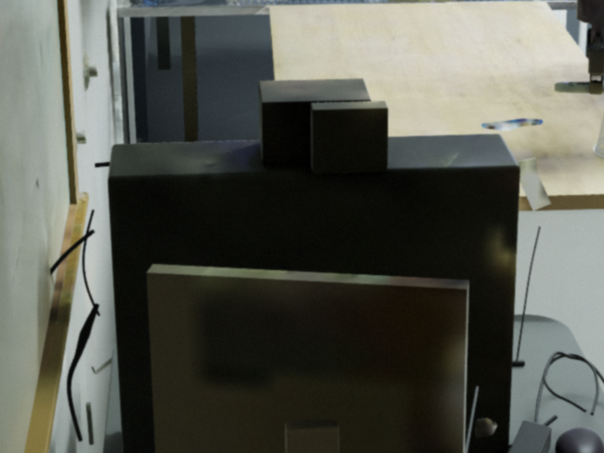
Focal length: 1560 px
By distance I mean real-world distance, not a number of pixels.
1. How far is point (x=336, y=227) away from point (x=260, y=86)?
about 0.20 m
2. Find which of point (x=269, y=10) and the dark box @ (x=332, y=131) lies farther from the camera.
point (x=269, y=10)
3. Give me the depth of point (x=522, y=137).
about 2.75 m
